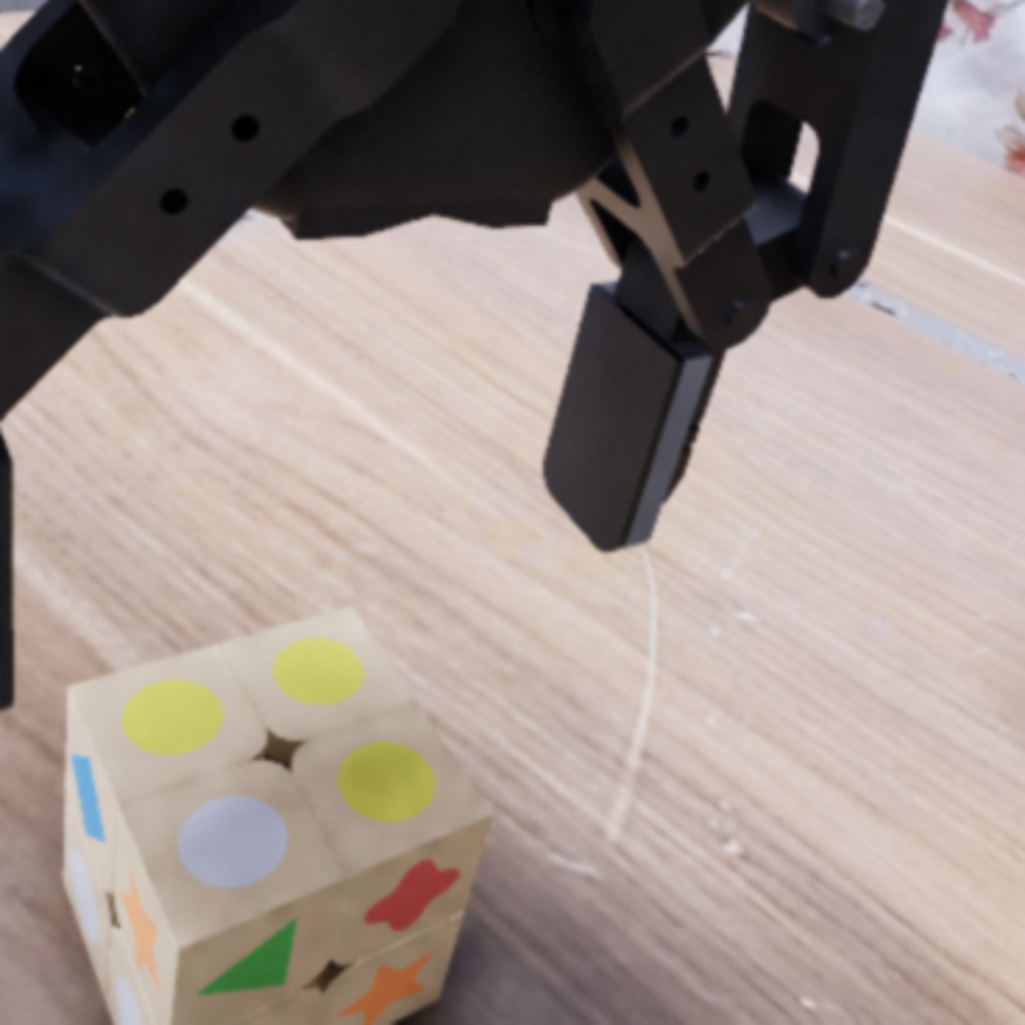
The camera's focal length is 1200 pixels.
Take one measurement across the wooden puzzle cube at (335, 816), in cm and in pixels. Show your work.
Actual size ≈ 7.1 cm
Opposite edges: (64, 816), (492, 816)
Size in pixels = 492 - 64 = 428 px
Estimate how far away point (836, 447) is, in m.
0.400
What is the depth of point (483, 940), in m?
0.220
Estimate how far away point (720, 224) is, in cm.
14.6
